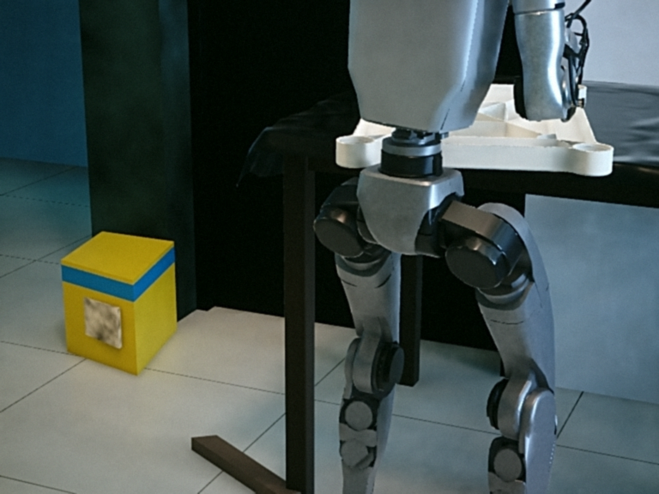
the yellow carton at (125, 297) real width (m): 0.29
the dark brown bar at (231, 460) distance from lens (m): 2.46
measured distance the yellow carton at (125, 297) to the dark brown bar at (231, 460) (m): 0.60
